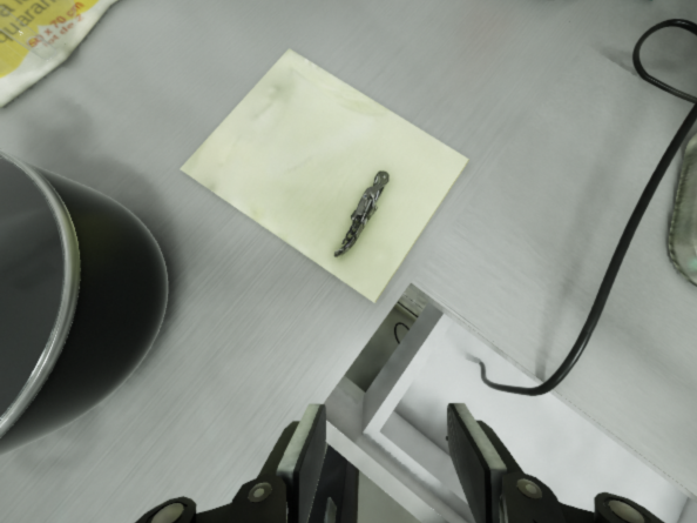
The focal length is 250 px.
Distance-wise, which is closer to the fingertips: the yellow sheet at [295, 161] or the black pot at [126, 334]?
the black pot
Which way is the black cable at [566, 367] from the gripper, left or right?
right
Left or right: which way must the jaws travel to line up with pixel [157, 379]?
left
Does pixel [242, 47] appear on the right-hand side relative to the gripper? (Y/N)
N
What planar move lines the claw up with pixel [81, 322], no forward motion in inches?
8.2in to the left, then 1.0in up
In the image seen by the wrist camera, must the arm shift upward or downward to aim at pixel [242, 47]?
up
